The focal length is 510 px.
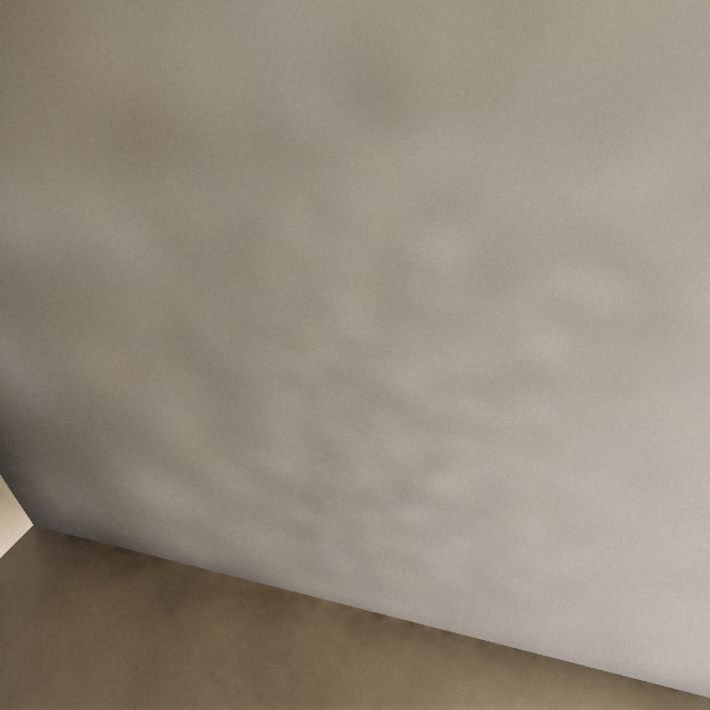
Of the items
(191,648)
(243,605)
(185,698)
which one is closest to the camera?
(185,698)

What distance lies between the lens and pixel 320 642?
7.576 feet

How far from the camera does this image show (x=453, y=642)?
225.5 centimetres

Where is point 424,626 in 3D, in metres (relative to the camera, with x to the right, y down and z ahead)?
(0.318, 1.245, 2.329)

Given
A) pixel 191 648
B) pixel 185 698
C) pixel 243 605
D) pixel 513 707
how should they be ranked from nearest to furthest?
pixel 513 707
pixel 185 698
pixel 191 648
pixel 243 605

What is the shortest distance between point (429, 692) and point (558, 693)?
1.692ft

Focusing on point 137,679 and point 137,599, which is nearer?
point 137,679

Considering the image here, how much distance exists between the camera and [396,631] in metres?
2.319

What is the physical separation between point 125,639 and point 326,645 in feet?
3.168

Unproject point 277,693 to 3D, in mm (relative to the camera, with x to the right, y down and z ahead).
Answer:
(-326, 1433, 2146)

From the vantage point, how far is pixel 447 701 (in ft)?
6.766

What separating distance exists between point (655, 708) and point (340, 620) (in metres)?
1.312

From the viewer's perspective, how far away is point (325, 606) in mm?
2454

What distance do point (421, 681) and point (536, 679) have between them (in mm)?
475

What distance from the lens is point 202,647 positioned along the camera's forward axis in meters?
2.342

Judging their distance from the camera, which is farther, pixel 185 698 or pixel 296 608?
pixel 296 608

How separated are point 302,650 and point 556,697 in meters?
1.077

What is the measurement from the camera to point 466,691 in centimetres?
208.7

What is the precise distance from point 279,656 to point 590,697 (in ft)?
4.289

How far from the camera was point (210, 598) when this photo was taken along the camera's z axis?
100.21 inches

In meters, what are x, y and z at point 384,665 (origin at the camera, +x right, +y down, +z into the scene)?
(0.128, 1.346, 2.203)

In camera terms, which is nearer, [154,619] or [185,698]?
[185,698]

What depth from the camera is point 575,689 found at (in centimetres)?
205.7
